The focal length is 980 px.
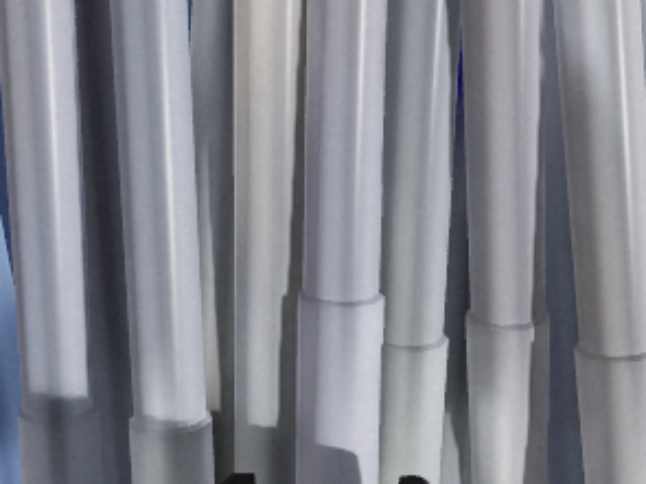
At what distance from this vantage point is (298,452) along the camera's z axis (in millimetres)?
122

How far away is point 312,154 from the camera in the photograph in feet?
0.37

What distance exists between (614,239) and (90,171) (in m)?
0.06

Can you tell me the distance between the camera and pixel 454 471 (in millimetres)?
129

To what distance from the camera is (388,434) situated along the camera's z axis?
4.76 inches

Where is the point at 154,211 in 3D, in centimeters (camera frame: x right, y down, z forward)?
(-2.0, -0.4, 11.4)

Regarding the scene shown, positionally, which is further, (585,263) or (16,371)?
(16,371)

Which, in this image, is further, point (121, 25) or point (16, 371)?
point (16, 371)

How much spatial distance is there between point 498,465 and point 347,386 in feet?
0.08

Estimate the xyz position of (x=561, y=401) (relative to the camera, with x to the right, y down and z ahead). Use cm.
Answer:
(3.0, 2.0, 12.3)

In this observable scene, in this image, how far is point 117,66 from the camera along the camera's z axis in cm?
11.3

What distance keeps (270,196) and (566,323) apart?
39 mm

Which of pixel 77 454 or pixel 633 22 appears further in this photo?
pixel 77 454

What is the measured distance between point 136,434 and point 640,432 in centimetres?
6.0

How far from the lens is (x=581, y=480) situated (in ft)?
0.41

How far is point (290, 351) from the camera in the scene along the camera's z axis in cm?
12.0

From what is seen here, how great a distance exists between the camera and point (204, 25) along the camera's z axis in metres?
0.12
